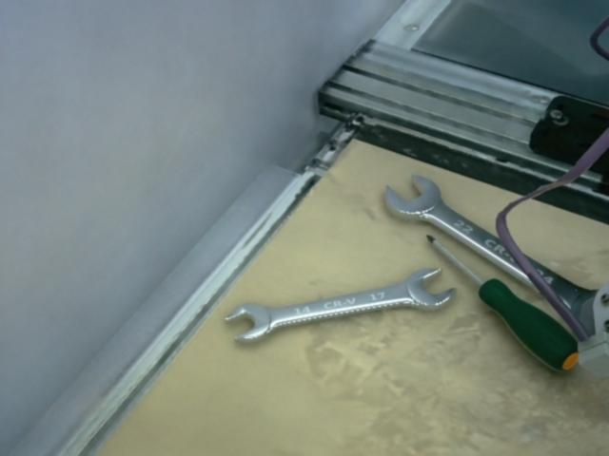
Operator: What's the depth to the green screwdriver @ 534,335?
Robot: 572 millimeters.
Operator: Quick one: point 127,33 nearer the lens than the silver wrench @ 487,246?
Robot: Yep.
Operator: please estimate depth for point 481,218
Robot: 684 millimeters.
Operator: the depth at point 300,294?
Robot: 644 millimeters.
